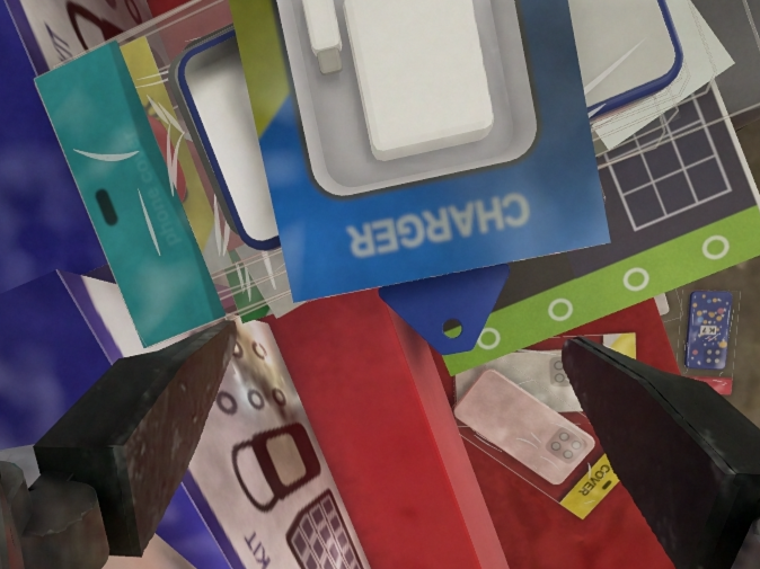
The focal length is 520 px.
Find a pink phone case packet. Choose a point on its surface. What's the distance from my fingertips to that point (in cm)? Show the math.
Where the fingertips would meet: pixel (399, 330), depth ~ 13.5 cm
Pink phone case packet: pixel (575, 482), depth ~ 63.5 cm
Ahead = object depth - fingertip depth = 63.5 - 13.5 = 50.0 cm
Right of the fingertips ~ 25.0 cm
Down from the fingertips ~ 19.2 cm
Straight-line distance = sqrt(ahead**2 + right**2 + down**2) = sqrt(50.0**2 + 25.0**2 + 19.2**2) = 59.1 cm
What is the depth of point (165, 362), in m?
0.093
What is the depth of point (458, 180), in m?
0.146
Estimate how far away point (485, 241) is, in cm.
14.7
